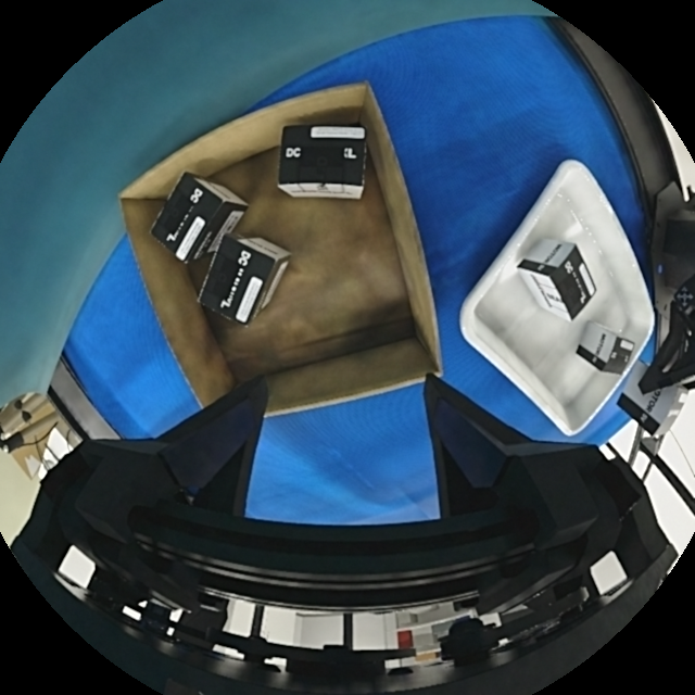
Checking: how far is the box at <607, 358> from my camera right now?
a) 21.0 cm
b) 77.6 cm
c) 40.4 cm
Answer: a
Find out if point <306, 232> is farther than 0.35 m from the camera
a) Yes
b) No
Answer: b
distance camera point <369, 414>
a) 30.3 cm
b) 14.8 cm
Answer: a
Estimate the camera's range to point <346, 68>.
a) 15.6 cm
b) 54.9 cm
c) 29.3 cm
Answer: a
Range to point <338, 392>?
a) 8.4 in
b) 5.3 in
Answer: a
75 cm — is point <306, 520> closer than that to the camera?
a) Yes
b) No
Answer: a
